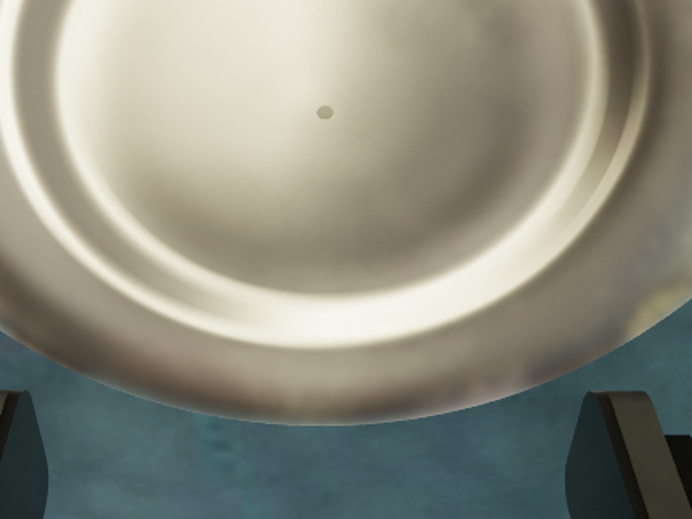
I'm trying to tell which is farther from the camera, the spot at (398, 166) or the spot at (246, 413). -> spot at (246, 413)
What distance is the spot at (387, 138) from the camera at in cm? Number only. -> 8
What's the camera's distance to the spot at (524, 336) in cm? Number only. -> 10
